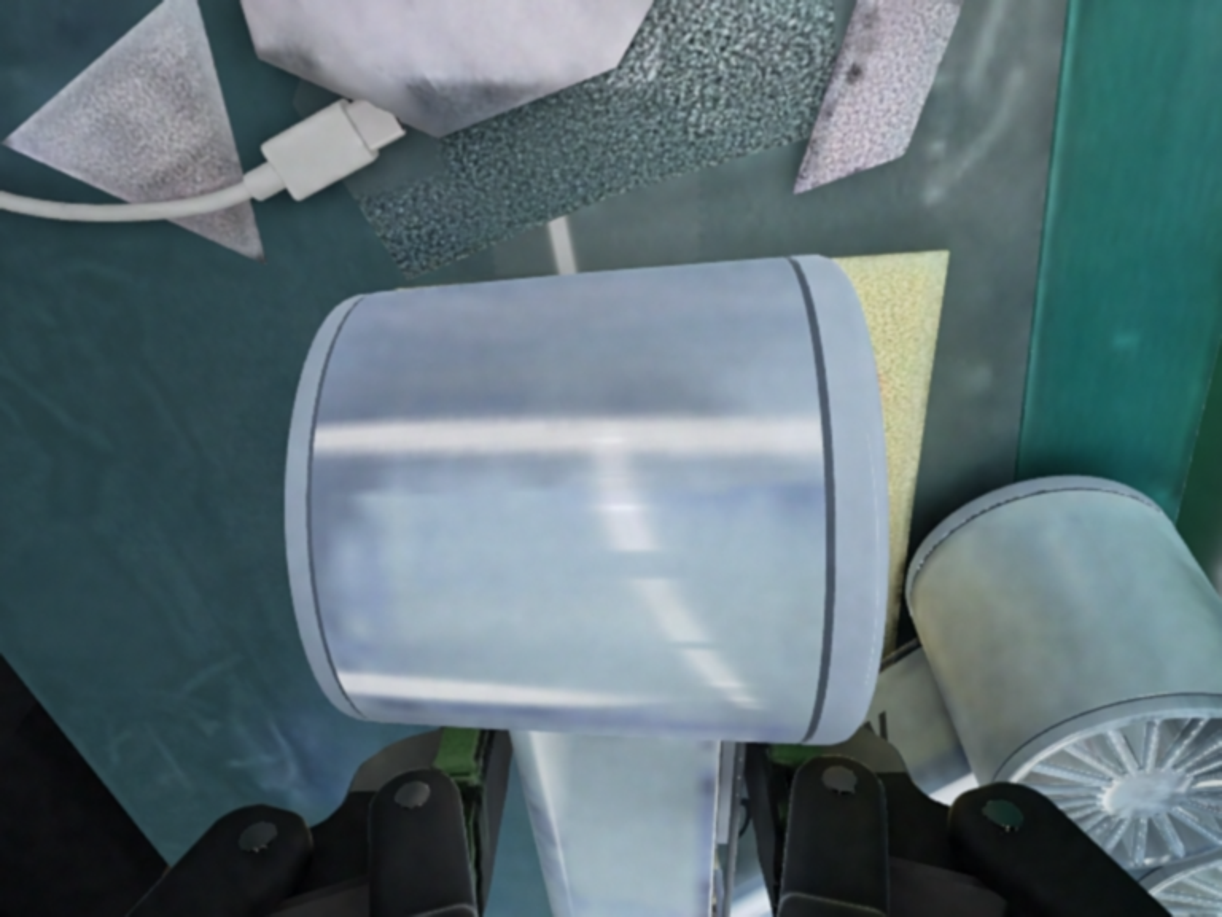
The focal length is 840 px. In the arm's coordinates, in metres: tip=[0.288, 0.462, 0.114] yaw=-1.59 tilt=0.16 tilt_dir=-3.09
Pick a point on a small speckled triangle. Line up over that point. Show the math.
Small speckled triangle: at (169, 118)
Where the gripper would land: (619, 517)
Offset right in the picture ~ -0.075 m
Offset up in the picture ~ 0.091 m
Picture right, in the arm's axes = (cos(yaw), sin(yaw)) = (cos(-1.59), sin(-1.59)) = (-0.019, -1.000)
Picture up, in the arm's axes = (-sin(yaw), cos(yaw)) = (1.000, -0.019)
Move = offset right * picture right + offset up * picture up = -0.075 * (-0.019, -1.000) + 0.091 * (1.000, -0.019) = (0.092, 0.073) m
New position = tip + move = (0.288, 0.462) + (0.092, 0.073) = (0.380, 0.535) m
Length of the move = sqrt(0.092**2 + 0.073**2) = 0.117 m
Lined up to begin with (within 0.02 m)? 0.117 >= 0.02, so no
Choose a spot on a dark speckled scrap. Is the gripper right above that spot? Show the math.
Dark speckled scrap: at (460, 201)
Where the gripper would land: (619, 517)
Offset right in the picture ~ -0.026 m
Offset up in the picture ~ 0.074 m
Picture right, in the arm's axes = (cos(yaw), sin(yaw)) = (cos(-1.59), sin(-1.59)) = (-0.019, -1.000)
Picture up, in the arm's axes = (-sin(yaw), cos(yaw)) = (1.000, -0.019)
Move = offset right * picture right + offset up * picture up = -0.026 * (-0.019, -1.000) + 0.074 * (1.000, -0.019) = (0.074, 0.025) m
New position = tip + move = (0.288, 0.462) + (0.074, 0.025) = (0.362, 0.487) m
Length of the move = sqrt(0.074**2 + 0.025**2) = 0.078 m
Lined up (within 0.02 m)? 0.078 >= 0.02, so no
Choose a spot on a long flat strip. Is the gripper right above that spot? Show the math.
Long flat strip: at (869, 132)
Where the gripper would land: (619, 517)
Offset right in the picture ~ 0.046 m
Offset up in the picture ~ 0.083 m
Picture right, in the arm's axes = (cos(yaw), sin(yaw)) = (cos(-1.59), sin(-1.59)) = (-0.019, -1.000)
Picture up, in the arm's axes = (-sin(yaw), cos(yaw)) = (1.000, -0.019)
Move = offset right * picture right + offset up * picture up = 0.046 * (-0.019, -1.000) + 0.083 * (1.000, -0.019) = (0.082, -0.048) m
New position = tip + move = (0.288, 0.462) + (0.082, -0.048) = (0.370, 0.414) m
Length of the move = sqrt(0.082**2 + (-0.048)**2) = 0.095 m
Lined up (within 0.02 m)? 0.095 >= 0.02, so no
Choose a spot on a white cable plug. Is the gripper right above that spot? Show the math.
White cable plug: at (296, 167)
Where the gripper would land: (619, 517)
Offset right in the picture ~ -0.054 m
Offset up in the picture ~ 0.082 m
Picture right, in the arm's axes = (cos(yaw), sin(yaw)) = (cos(-1.59), sin(-1.59)) = (-0.019, -1.000)
Picture up, in the arm's axes = (-sin(yaw), cos(yaw)) = (1.000, -0.019)
Move = offset right * picture right + offset up * picture up = -0.054 * (-0.019, -1.000) + 0.082 * (1.000, -0.019) = (0.083, 0.052) m
New position = tip + move = (0.288, 0.462) + (0.083, 0.052) = (0.371, 0.514) m
Length of the move = sqrt(0.083**2 + 0.052**2) = 0.098 m
Lined up (within 0.02 m)? 0.098 >= 0.02, so no
